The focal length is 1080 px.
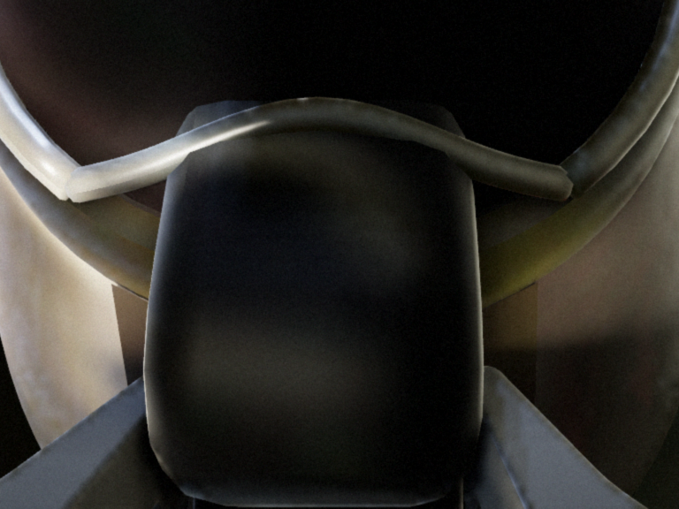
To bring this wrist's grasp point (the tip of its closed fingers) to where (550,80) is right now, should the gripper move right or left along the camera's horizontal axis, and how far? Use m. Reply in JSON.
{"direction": "right", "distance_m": 0.022}

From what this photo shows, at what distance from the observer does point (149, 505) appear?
99 mm

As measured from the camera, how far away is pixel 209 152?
0.330 feet

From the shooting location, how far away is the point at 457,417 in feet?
0.298

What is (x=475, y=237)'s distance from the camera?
0.099 meters

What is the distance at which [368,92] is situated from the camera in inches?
4.16

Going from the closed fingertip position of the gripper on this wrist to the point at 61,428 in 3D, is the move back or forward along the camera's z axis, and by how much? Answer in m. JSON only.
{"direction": "forward", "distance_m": 0.049}

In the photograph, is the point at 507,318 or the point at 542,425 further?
the point at 507,318

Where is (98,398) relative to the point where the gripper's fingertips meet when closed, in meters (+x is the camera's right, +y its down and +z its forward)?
(-0.030, 0.001, 0.024)

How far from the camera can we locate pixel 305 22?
10.8 centimetres

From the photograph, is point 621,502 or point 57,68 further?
point 57,68

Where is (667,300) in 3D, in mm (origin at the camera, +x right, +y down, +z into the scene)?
(45, 6, 145)

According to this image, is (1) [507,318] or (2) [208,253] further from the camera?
(1) [507,318]

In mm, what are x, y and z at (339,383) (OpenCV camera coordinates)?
(0, 11, 89)

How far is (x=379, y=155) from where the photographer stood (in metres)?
0.099

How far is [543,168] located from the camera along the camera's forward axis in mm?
102

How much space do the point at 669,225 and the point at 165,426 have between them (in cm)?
7.1

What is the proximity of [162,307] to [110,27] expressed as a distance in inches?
1.31

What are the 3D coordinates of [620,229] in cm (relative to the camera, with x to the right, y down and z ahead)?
(3.1, -0.3, 11.9)

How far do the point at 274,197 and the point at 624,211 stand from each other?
0.043 meters

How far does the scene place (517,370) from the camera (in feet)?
0.406

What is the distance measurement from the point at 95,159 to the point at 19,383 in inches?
3.33

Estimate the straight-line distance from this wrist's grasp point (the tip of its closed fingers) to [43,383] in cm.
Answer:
5.7

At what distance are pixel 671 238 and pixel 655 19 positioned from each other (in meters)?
0.034
